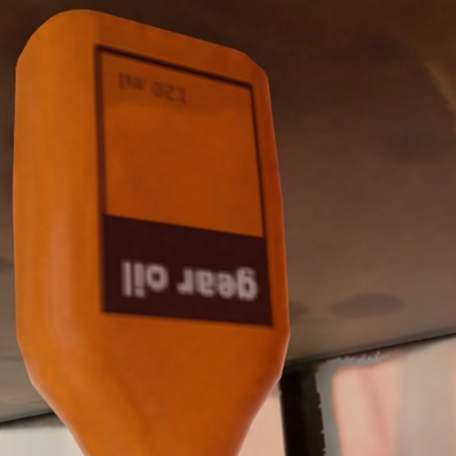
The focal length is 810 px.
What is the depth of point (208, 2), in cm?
20.1
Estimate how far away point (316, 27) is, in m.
0.212
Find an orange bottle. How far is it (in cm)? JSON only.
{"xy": [153, 302], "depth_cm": 15.3}
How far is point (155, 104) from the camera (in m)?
0.165
